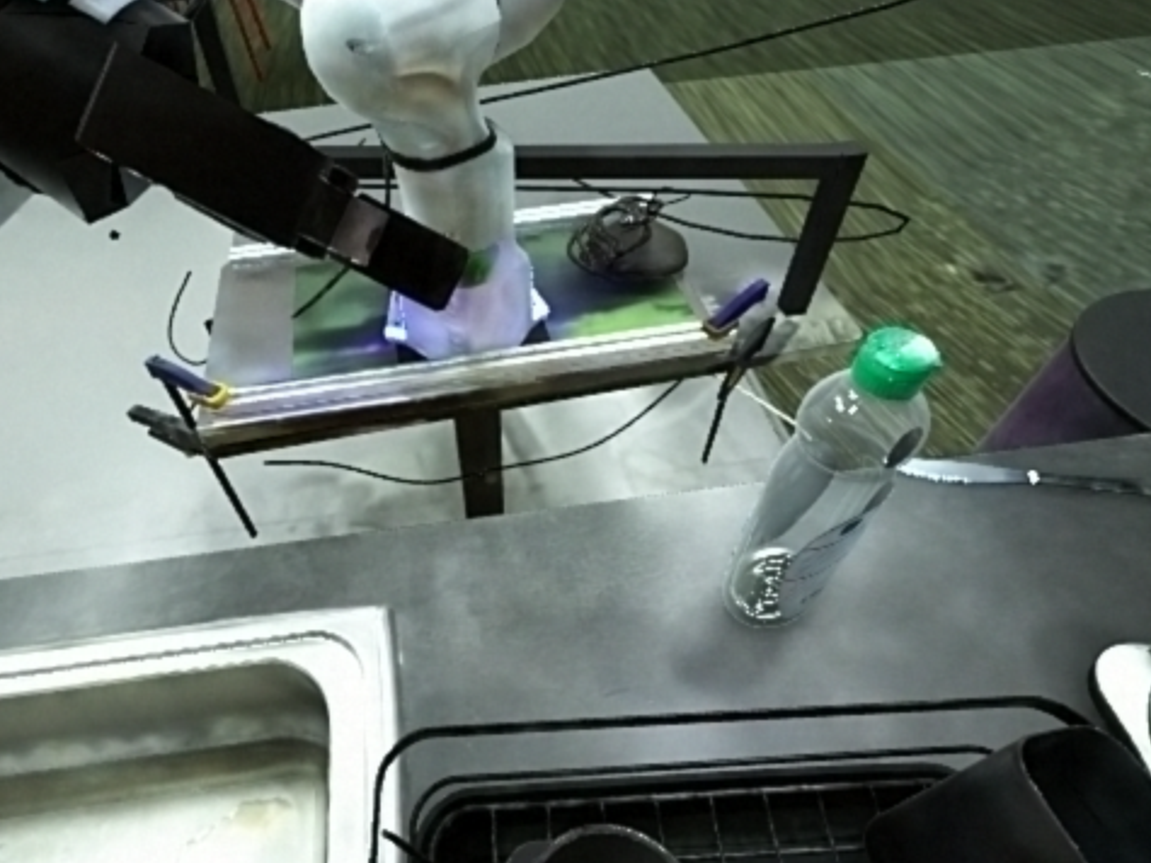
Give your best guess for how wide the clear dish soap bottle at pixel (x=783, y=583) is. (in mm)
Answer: approx. 65 millimetres
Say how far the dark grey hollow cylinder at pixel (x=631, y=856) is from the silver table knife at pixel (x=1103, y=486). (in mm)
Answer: approx. 496 millimetres
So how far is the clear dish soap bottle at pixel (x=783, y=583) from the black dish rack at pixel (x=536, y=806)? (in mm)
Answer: approx. 185 millimetres
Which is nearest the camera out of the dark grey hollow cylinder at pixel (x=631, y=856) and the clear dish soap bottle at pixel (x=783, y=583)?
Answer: the dark grey hollow cylinder
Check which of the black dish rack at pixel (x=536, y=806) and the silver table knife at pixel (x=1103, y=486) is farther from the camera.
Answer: the silver table knife
